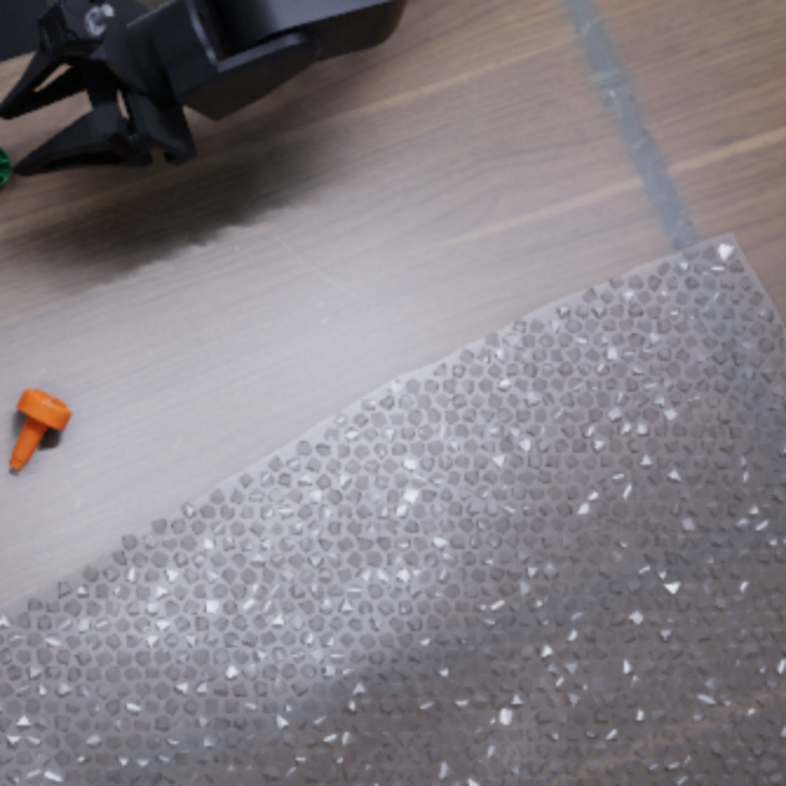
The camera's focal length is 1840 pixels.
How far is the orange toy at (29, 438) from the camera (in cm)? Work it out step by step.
Real span ~ 5.2 cm
Endpoints: (14, 469), (51, 395)
Apparent span = sqrt((51 - 14)**2 + (469 - 395)**2) = 83 px
Depth = focal length * real span / apparent span = 1840 * 5.2 / 83 = 115.3 cm
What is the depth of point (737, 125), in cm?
123.9
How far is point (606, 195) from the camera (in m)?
1.22
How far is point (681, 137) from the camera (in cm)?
123.5
